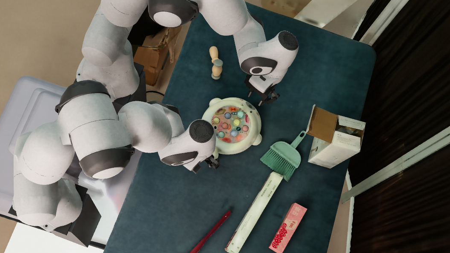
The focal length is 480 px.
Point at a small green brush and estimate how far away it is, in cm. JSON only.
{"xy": [288, 156], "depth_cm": 172.3}
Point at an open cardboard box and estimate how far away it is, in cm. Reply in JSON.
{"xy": [350, 146], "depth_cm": 160.6}
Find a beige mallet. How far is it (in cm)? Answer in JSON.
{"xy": [215, 70], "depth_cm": 173.1}
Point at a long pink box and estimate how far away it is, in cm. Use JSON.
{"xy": [280, 241], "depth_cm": 161.6}
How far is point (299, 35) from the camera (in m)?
1.867
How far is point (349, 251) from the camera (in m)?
2.280
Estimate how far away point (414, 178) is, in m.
1.782
